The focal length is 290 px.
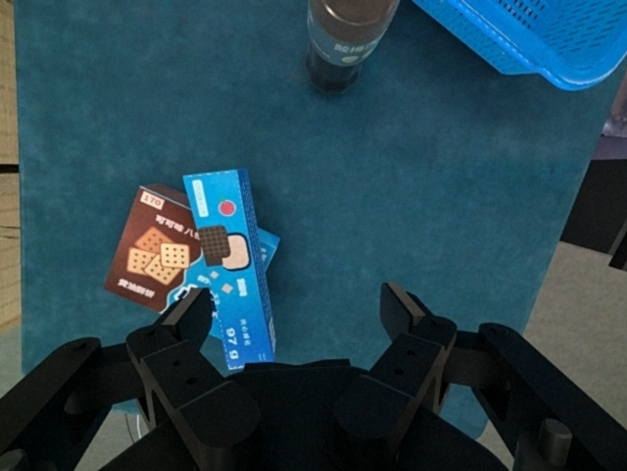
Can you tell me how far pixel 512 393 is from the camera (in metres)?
0.08

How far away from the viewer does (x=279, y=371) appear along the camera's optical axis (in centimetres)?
8.1

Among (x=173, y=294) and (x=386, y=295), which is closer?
(x=386, y=295)

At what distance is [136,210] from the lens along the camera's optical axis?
12.66 inches

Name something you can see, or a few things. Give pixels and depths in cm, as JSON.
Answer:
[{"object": "blue cookie box", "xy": [231, 210], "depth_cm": 28.2}]

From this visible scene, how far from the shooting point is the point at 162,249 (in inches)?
13.10

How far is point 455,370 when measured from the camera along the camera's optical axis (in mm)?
99

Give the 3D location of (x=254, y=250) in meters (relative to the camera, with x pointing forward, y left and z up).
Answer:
(0.300, 0.062, -0.016)

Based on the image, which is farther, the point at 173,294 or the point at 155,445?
the point at 173,294

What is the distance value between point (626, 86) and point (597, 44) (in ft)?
1.20

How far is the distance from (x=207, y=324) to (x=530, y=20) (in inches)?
18.24

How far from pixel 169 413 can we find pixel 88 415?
0.156 feet

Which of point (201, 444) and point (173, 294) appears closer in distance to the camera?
point (201, 444)

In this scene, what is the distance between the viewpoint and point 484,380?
9.7cm

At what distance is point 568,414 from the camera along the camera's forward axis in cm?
6.5

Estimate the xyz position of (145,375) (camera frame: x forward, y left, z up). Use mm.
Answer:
(78, 45, -38)

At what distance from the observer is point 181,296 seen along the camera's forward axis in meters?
0.35

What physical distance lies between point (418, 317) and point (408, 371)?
0.04m
